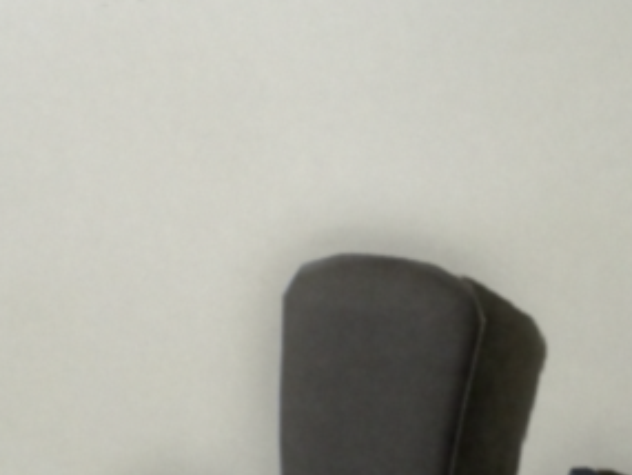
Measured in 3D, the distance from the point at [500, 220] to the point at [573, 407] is 2.8 cm.
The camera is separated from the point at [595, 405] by 10.9 cm.
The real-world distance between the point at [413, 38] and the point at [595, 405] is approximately 5.4 cm.
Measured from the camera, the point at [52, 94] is 10.7 cm away.
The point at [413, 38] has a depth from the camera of 10.2 cm.
